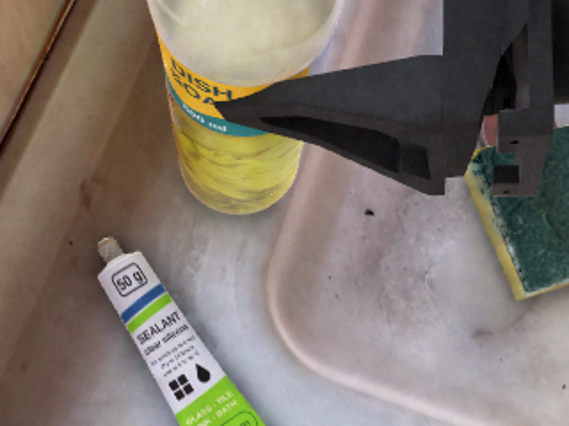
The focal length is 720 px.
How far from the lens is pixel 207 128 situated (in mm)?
261

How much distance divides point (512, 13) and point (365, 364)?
303 mm

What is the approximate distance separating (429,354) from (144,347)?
0.689 feet

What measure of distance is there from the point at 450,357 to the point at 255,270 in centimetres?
17.0

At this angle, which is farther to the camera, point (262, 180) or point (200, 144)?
point (262, 180)

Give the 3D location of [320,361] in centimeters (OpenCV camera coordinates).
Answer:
(2.2, 9.0, 43.8)

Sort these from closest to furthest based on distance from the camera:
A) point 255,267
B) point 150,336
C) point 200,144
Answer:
point 200,144 → point 150,336 → point 255,267

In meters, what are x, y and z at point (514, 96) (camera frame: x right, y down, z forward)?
(0.076, -0.038, 0.241)

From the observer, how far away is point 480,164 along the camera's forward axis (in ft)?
1.59

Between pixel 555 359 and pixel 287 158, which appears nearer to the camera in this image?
pixel 287 158

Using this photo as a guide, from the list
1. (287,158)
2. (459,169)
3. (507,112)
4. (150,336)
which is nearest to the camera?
(507,112)

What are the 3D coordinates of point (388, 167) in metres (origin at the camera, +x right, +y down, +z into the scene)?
(0.034, -0.015, 0.241)

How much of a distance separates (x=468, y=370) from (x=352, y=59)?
21.5 centimetres

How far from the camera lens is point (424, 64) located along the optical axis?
192 mm

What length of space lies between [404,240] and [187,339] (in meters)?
0.20

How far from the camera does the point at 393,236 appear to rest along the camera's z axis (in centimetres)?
49.1

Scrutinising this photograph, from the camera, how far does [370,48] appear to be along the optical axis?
1.666 ft

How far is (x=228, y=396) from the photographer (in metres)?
0.34

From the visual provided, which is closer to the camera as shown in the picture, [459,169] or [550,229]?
[459,169]

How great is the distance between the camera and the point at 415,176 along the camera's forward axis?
23.4 cm

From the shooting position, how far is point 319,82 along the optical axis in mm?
211

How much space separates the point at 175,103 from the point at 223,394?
0.15 metres

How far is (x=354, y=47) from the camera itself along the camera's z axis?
0.46m
